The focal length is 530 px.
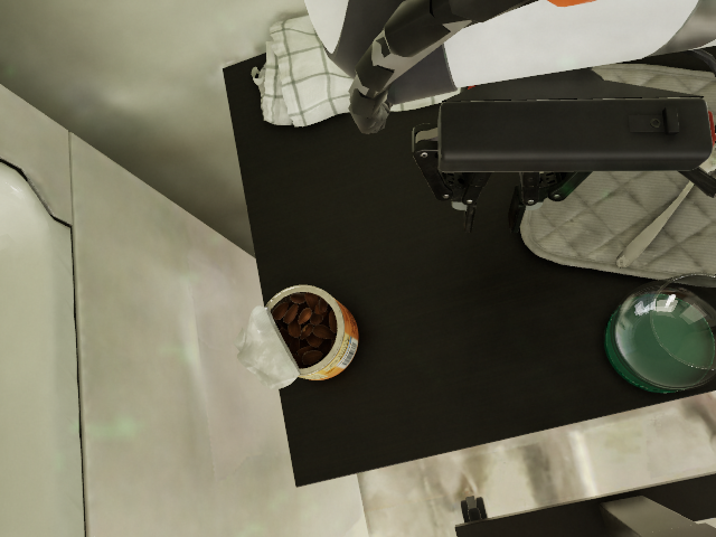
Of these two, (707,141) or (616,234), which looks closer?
(707,141)

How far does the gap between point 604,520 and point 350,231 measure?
0.792 m

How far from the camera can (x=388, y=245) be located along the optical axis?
1.842ft

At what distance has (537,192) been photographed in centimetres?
40.4

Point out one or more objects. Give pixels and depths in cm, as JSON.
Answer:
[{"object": "orange open can", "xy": [251, 341], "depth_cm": 50.2}]

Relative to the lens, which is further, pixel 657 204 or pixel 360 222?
pixel 360 222

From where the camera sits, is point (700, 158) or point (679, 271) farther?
point (679, 271)

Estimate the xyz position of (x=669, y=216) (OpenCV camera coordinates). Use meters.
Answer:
(0.284, -0.047, 0.488)

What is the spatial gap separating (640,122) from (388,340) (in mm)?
329

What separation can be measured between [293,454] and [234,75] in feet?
1.494

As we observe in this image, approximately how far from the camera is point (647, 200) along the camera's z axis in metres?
0.503

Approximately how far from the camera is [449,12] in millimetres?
101

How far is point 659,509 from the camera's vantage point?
2.793 ft

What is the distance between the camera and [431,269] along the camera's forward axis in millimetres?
545

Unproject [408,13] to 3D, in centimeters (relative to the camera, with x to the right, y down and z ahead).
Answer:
(1.0, -5.1, 10.7)

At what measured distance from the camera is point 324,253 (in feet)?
1.889

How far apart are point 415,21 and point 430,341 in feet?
1.446

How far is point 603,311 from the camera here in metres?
0.497
